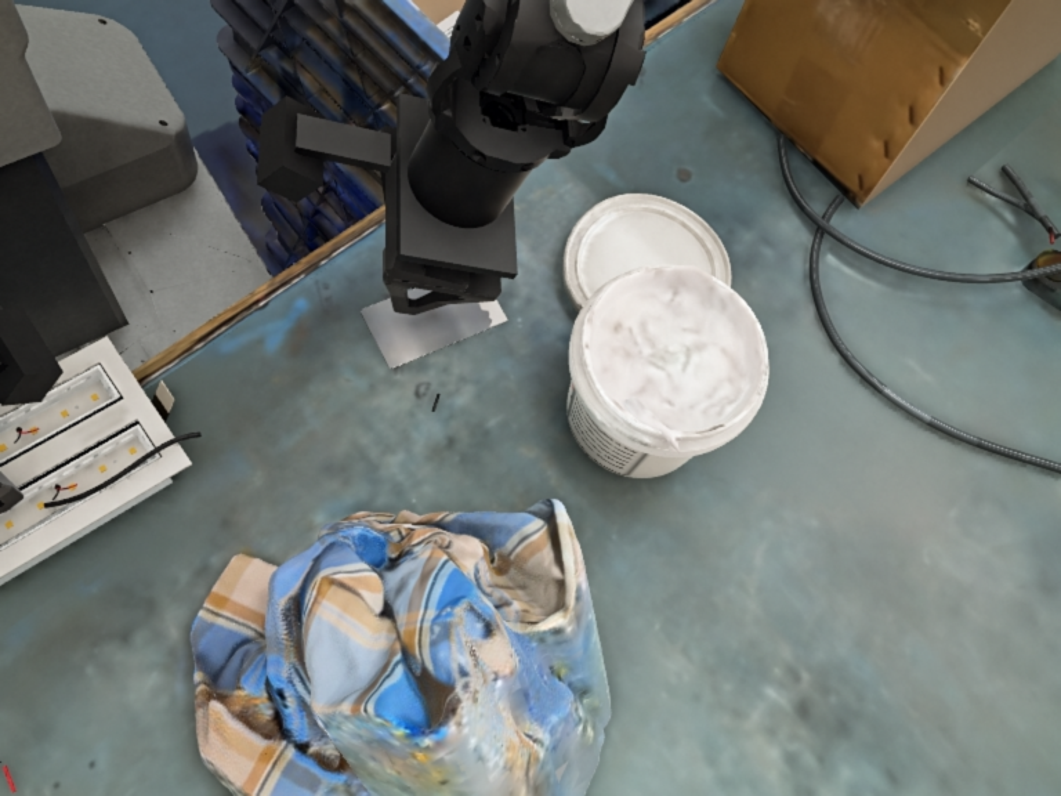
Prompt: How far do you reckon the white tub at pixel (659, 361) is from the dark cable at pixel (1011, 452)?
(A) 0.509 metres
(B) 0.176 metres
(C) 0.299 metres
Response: C

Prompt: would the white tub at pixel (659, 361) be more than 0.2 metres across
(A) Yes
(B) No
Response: B

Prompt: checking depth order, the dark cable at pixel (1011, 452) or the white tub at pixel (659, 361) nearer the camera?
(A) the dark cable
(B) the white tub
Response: B

